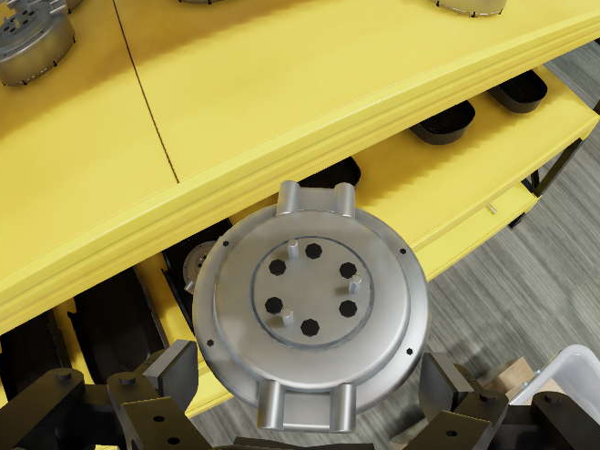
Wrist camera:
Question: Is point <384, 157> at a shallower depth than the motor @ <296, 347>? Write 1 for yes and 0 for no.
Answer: 0

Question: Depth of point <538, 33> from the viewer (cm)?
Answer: 29.6

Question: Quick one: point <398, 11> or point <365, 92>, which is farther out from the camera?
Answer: point <398, 11>

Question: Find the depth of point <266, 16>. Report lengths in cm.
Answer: 31.5

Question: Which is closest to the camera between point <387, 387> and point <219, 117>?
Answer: point <387, 387>

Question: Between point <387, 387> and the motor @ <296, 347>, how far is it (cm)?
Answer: 3.5

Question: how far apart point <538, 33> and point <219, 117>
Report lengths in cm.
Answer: 30.5

